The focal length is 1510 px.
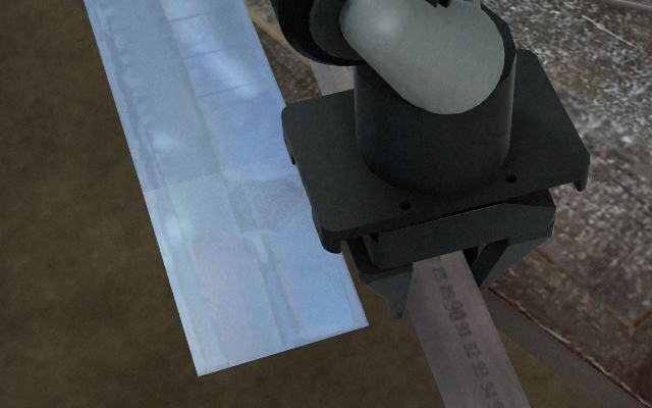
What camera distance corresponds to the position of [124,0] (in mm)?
758

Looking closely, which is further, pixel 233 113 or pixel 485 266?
pixel 233 113

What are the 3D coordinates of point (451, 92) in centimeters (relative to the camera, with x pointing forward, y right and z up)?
(49.3, 4.1, 3.6)

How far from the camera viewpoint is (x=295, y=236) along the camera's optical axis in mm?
667

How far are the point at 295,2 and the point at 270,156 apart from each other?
0.23m

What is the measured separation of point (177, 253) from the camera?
2.176ft

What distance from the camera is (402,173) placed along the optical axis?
537mm

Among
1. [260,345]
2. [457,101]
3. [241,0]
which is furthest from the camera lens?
[241,0]

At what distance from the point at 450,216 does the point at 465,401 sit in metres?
0.08

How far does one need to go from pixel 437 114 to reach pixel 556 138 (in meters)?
0.07

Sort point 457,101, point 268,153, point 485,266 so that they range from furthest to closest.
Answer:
point 268,153 → point 485,266 → point 457,101

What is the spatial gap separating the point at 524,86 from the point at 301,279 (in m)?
0.14

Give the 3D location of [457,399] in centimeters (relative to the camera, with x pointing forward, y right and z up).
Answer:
(58.3, 5.1, -7.5)

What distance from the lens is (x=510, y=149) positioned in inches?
21.81

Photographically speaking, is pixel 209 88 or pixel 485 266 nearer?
pixel 485 266

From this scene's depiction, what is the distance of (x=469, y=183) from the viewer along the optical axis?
0.54 m

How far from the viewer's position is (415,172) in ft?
1.75

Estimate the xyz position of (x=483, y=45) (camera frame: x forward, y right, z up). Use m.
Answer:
(0.492, 0.051, 0.052)

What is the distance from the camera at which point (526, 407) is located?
0.58 metres

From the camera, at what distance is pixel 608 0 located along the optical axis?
0.73m

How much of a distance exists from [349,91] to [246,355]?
13.1 cm

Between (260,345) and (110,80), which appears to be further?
(110,80)

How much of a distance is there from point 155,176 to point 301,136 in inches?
5.50
